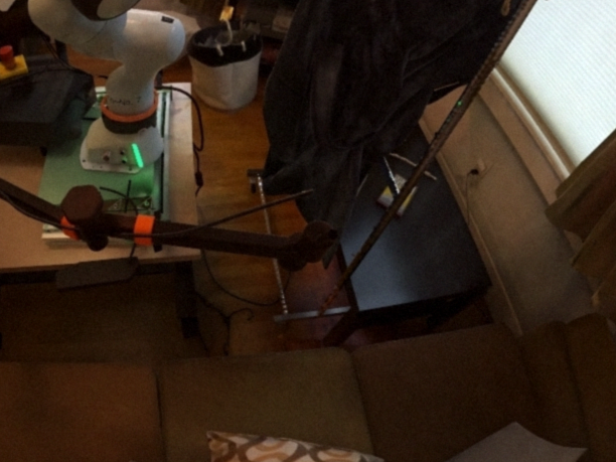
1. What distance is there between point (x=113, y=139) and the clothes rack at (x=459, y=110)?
74.6cm
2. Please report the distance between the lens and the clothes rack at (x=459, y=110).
65.3cm
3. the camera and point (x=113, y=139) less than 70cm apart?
no
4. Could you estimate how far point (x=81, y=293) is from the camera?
144.4cm
